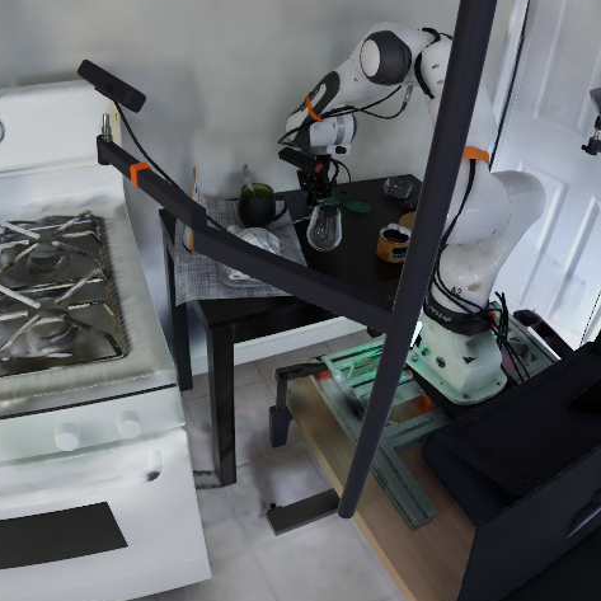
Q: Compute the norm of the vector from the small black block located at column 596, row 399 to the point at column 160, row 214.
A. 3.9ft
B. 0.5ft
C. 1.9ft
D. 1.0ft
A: A
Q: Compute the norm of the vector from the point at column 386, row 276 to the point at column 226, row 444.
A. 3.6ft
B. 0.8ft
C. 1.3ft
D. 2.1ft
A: D
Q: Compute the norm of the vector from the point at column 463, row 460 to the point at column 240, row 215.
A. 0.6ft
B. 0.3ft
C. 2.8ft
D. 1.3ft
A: C
